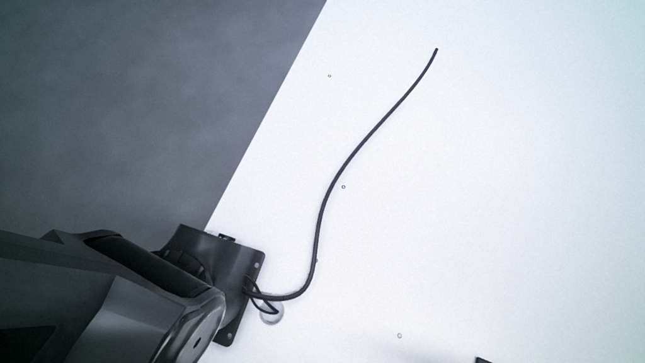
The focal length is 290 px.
Is the surface at 50,213 farther from the camera than the surface at 72,57?
[a] Yes [b] No
[b]

What's the straight distance from the surface at 241,24 over to the surface at 72,57?
[a] 468mm [b] 809mm
[b]

What is the depth value of the surface at 241,24?
[a] 729mm [b] 1396mm [c] 380mm [d] 2674mm
[b]

Which is the more faraway one, the surface at 276,201 or the surface at 422,326?
[a] the surface at 276,201 [b] the surface at 422,326
[a]

